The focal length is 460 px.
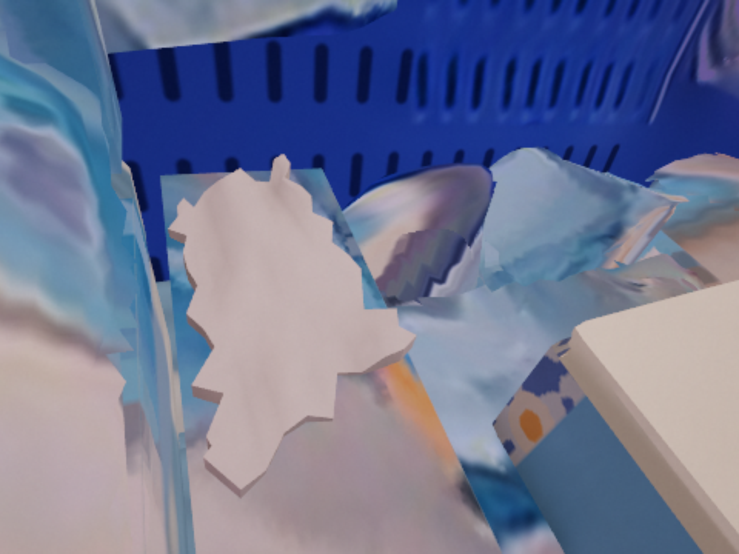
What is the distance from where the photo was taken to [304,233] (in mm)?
170

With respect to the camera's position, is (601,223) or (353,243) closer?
(353,243)

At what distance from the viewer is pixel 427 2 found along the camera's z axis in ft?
0.74

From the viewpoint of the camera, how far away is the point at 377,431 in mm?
132

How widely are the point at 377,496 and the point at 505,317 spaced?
131 millimetres

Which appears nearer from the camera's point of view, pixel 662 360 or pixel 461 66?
pixel 662 360

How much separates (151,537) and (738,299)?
196mm

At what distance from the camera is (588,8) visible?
10.14 inches

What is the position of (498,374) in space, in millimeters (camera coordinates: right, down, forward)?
(58, 44, 201)

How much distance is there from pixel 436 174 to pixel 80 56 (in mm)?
147

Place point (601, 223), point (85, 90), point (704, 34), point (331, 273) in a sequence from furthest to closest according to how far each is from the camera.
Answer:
point (704, 34) → point (601, 223) → point (331, 273) → point (85, 90)

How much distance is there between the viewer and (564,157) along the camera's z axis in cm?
32.3

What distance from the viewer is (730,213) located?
0.26m

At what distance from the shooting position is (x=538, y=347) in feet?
0.71

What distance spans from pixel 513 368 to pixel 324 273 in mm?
103

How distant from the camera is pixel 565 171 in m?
0.28

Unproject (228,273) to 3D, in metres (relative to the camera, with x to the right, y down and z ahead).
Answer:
(-0.046, -0.001, 0.153)
